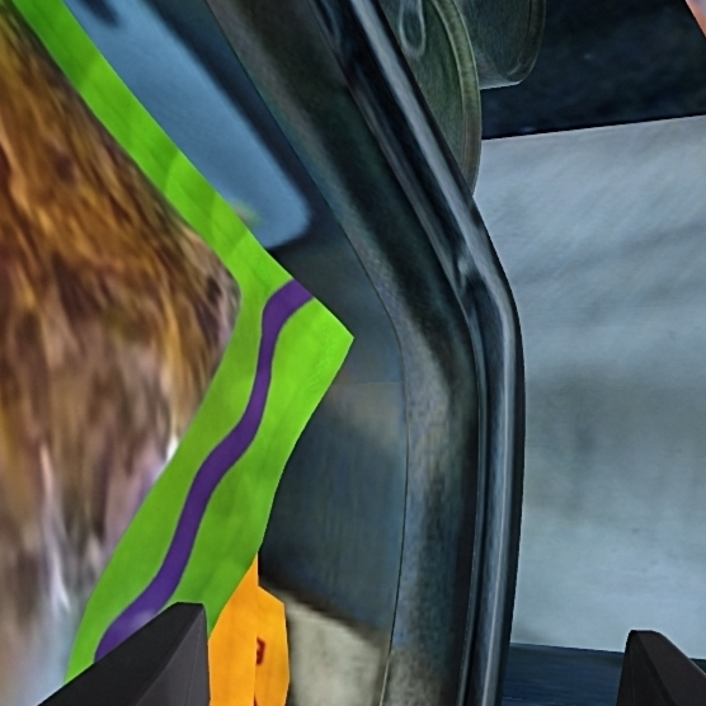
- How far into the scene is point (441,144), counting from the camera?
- 32.3 centimeters
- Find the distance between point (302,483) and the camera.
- 36.2 centimeters
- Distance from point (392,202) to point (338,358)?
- 4.2 centimeters
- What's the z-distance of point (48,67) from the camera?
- 24.1 centimeters
